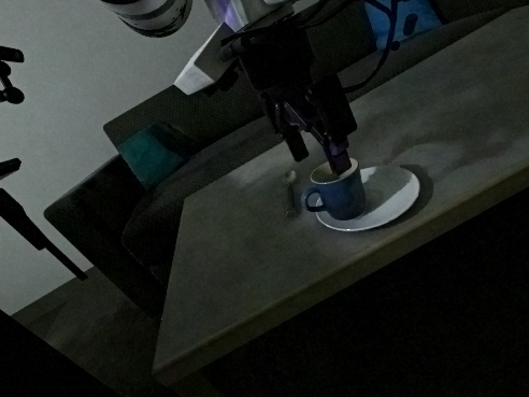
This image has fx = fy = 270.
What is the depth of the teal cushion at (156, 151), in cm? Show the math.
Physical span ≈ 24.5 cm
Endpoints: (132, 169), (177, 137)
Apparent span = √((177 − 132)² + (169 − 137)²) = 55 px
Distance from the camera = focal length × physical span ÷ apparent span = 270 × 24.5 ÷ 55 = 120.3 cm
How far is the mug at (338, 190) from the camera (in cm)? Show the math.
Physical span ≈ 8.0 cm
Endpoints: (302, 196), (364, 187)
Apparent span = √((364 − 302)² + (196 − 187)²) = 63 px
Distance from the camera = focal length × physical span ÷ apparent span = 270 × 8.0 ÷ 63 = 34.3 cm
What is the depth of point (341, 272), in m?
0.315
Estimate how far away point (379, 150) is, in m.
0.494
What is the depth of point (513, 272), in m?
0.637
